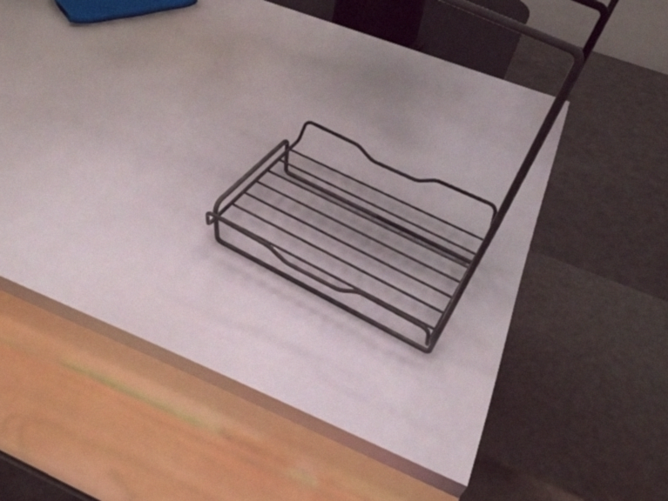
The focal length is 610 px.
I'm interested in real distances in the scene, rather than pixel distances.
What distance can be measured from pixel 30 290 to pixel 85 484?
152 mm

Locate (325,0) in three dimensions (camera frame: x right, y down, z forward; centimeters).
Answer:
(-1.8, -51.3, 125.6)

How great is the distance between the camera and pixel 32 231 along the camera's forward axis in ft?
1.611

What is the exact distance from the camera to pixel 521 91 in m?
0.720

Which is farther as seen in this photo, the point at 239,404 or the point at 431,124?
the point at 431,124

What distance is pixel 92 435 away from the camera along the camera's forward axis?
1.345 feet

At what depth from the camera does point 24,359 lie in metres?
0.439

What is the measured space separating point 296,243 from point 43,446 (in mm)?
239

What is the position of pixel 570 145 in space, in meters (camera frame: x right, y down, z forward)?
(0.661, -0.294, 1.717)

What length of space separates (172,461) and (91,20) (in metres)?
0.521

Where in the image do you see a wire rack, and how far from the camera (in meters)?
(576, 71), 0.270 meters

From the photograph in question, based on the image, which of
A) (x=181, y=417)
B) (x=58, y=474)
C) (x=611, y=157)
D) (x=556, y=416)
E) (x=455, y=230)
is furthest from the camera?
(x=611, y=157)

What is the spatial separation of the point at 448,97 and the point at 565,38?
1696mm

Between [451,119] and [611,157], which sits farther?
[611,157]

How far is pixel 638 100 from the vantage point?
192.3cm

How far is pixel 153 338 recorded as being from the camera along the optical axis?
0.440 m

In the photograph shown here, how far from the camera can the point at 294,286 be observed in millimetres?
489

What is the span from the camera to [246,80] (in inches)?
26.21
